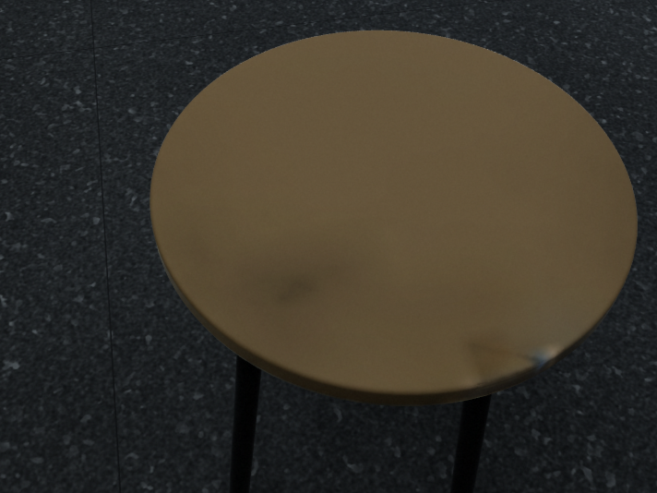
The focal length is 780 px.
The z-distance from the camera to the stool at (x=363, y=212) is fifty-one centimetres.
Comparing how far the surface at (x=175, y=66) and the surface at (x=13, y=286) are from the camera, the farther is the surface at (x=175, y=66).
The camera is separated from the surface at (x=133, y=22) by one hundred thirty-six centimetres.
